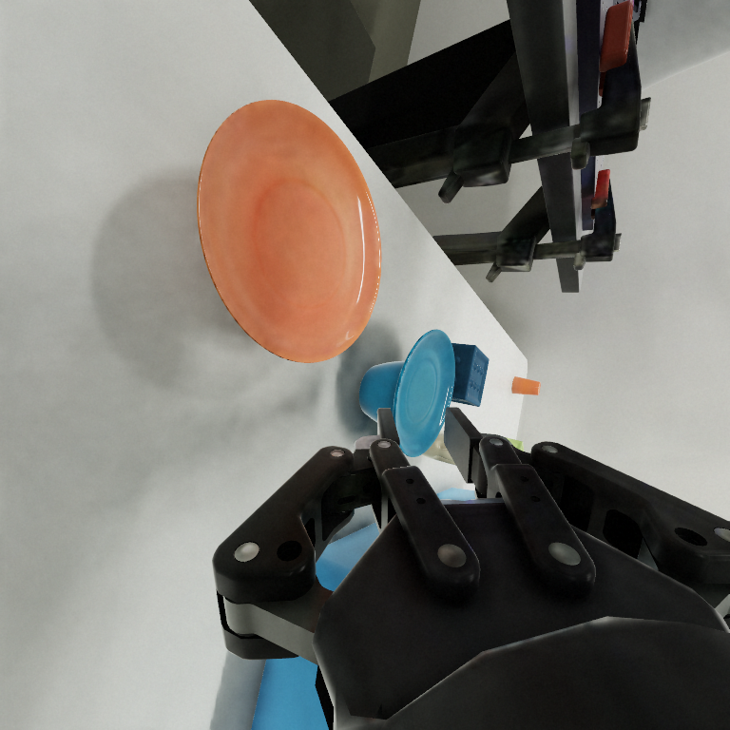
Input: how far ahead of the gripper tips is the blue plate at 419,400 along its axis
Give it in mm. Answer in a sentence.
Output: Depth-wise, along the approach, the blue plate at 419,400 lies in front of the fingers by 74 millimetres.
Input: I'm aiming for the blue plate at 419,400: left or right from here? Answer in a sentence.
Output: The blue plate at 419,400 is positioned to the gripper's right.
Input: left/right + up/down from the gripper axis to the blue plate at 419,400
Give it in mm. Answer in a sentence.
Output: In the tool frame, pointing the fingers straight at the blue plate at 419,400 calls for a shift of 17 millimetres to the right and 17 millimetres down.
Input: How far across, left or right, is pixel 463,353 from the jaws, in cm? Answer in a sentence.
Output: The sideways correction needed to align the end effector with pixel 463,353 is 7.5 centimetres to the right.
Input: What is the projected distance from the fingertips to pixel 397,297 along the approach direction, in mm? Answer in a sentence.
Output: Ignoring sideways offset, pixel 397,297 is ahead of the fingertips along the gripper's axis by 136 millimetres.
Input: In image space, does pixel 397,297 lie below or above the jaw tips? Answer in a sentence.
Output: Pixel 397,297 appears above the jaw tips in the image.
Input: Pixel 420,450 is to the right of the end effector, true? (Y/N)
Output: Y
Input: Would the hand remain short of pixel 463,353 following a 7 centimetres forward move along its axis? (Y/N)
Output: Y
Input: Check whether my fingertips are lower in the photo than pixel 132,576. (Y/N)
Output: N.
